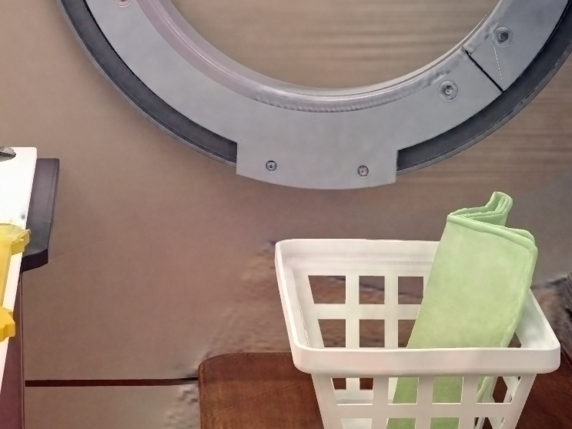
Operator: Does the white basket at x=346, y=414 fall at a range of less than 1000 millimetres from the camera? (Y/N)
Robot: Y
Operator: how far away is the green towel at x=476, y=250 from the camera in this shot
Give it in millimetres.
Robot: Around 883 millimetres
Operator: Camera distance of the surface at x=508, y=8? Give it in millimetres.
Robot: Around 944 millimetres
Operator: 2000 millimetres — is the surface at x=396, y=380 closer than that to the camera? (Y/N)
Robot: Y
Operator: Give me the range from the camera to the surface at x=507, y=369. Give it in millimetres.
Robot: Around 848 millimetres
